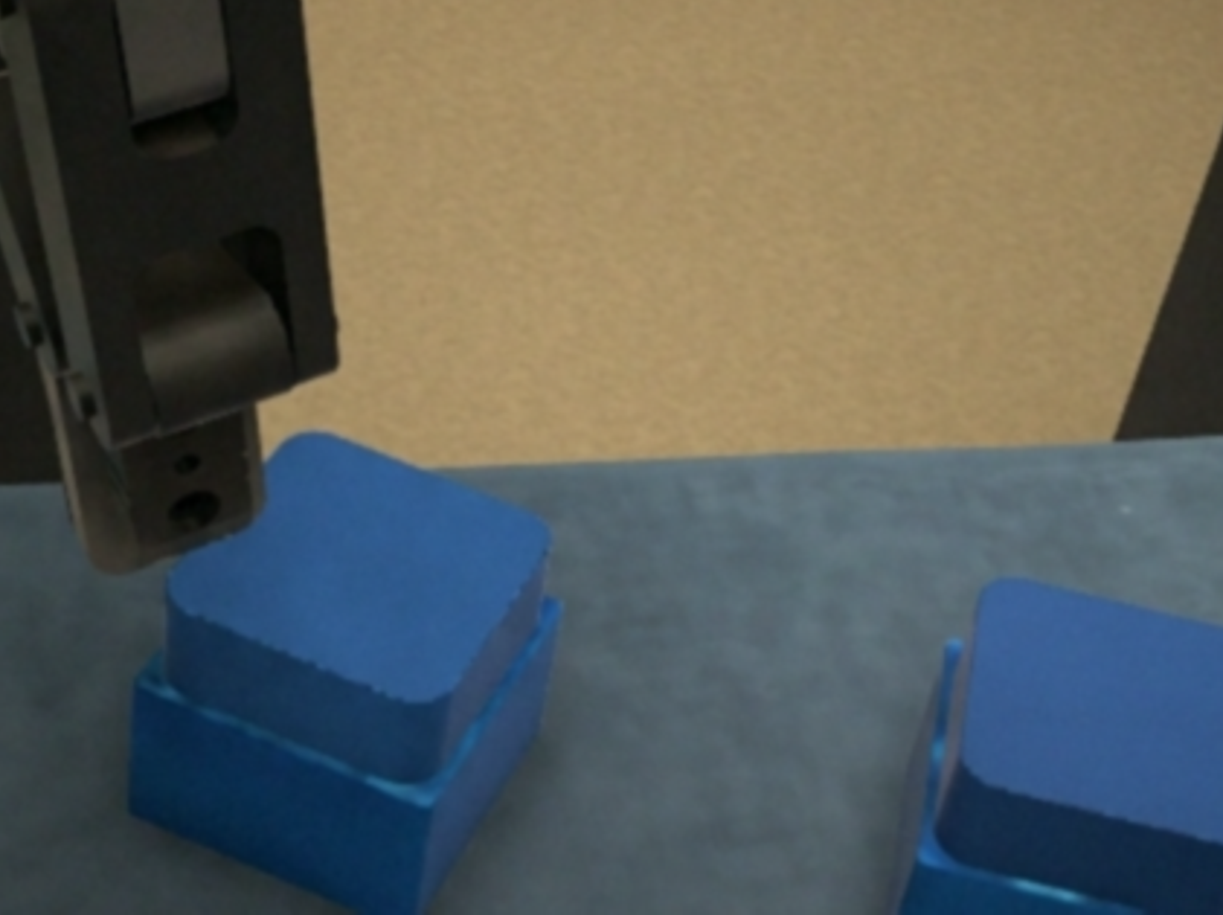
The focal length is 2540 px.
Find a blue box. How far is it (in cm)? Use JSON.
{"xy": [335, 637], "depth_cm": 46.9}
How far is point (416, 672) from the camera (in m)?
0.47
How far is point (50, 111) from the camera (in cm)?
21.8
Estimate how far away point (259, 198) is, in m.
0.23
